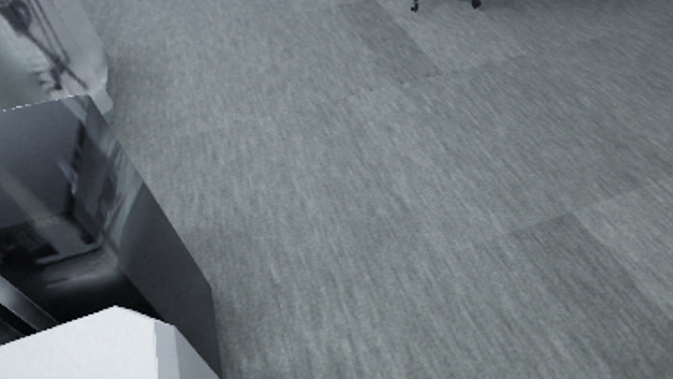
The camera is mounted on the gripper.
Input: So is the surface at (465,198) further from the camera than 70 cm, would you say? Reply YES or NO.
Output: YES
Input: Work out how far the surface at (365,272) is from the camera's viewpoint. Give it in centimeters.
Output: 132.8
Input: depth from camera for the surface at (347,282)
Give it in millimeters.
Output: 1309
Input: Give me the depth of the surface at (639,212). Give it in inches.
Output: 52.3
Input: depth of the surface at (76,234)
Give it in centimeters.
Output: 69.5
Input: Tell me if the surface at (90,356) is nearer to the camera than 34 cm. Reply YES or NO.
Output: NO
